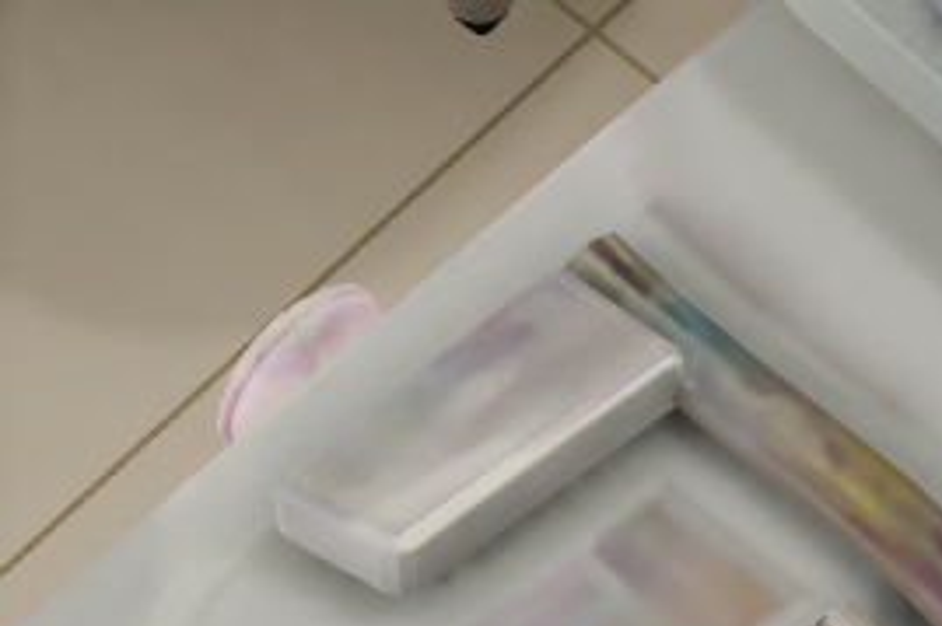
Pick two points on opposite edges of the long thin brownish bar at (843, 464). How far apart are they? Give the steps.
Real size ≈ 1.7 cm
Endpoints: (805, 506), (867, 440)
Size in the image = √((867 − 805)² + (506 − 440)²) = 91 px
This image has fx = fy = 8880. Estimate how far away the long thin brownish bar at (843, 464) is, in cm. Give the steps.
Distance from the camera = focal length × real size ÷ size in the image = 8880 × 1.7 ÷ 91 = 165.9 cm
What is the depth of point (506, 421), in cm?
162.6
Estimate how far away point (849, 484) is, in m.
1.631
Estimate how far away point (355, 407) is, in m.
1.650
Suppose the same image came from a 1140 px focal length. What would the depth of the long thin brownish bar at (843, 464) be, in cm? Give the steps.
Distance from the camera = focal length × real size ÷ size in the image = 1140 × 1.7 ÷ 91 = 21.3 cm
